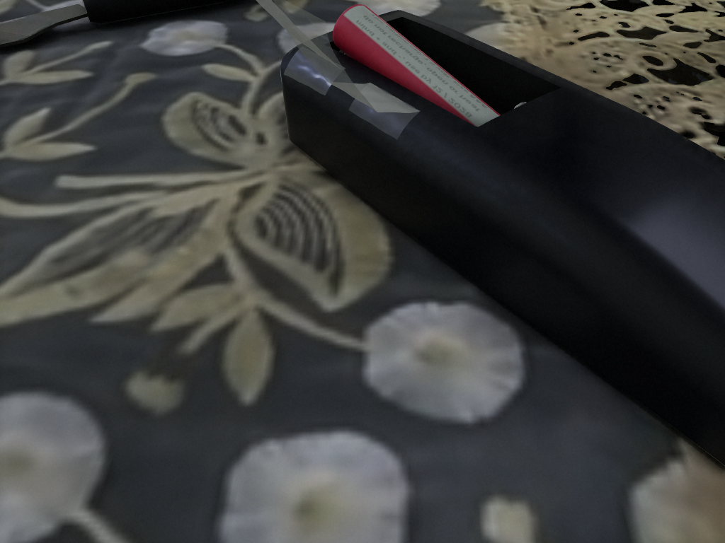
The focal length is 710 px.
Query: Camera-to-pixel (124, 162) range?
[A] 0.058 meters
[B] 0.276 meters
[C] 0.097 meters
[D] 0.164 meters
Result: D
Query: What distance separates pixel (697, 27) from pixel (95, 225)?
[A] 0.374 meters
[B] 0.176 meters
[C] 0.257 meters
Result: B
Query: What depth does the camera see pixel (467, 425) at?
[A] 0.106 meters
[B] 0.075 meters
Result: A
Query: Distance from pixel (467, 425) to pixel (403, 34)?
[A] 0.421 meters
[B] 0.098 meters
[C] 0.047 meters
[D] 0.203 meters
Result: B
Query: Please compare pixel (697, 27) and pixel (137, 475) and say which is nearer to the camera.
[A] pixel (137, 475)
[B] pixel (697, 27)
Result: A
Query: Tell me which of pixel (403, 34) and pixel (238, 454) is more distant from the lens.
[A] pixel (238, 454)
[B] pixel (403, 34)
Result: B
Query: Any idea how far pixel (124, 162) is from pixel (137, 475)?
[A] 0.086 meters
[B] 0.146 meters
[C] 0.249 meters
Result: A
